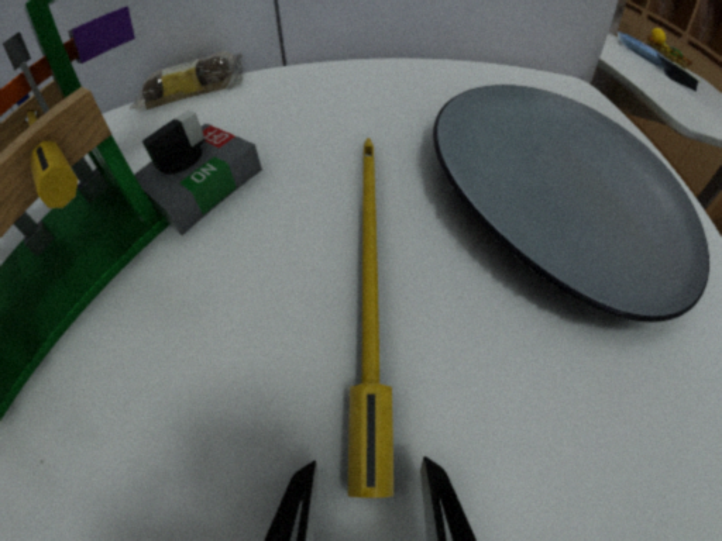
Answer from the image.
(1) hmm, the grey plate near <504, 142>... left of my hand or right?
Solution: Right
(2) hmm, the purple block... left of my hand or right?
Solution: Left
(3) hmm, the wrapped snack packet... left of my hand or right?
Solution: Left
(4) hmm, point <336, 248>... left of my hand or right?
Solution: Left
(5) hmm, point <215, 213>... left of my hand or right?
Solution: Left
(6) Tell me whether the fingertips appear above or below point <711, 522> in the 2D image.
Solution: Above
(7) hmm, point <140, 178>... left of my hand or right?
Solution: Left
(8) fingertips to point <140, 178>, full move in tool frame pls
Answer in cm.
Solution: Left: 14.6 cm, up: 8.4 cm and forward: 12.1 cm
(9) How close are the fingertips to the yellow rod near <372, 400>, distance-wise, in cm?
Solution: 2.3 cm
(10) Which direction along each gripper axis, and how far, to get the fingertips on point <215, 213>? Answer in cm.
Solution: Left: 9.2 cm, up: 5.7 cm and forward: 12.0 cm
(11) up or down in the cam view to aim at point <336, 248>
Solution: Up
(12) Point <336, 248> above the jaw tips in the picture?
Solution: Yes
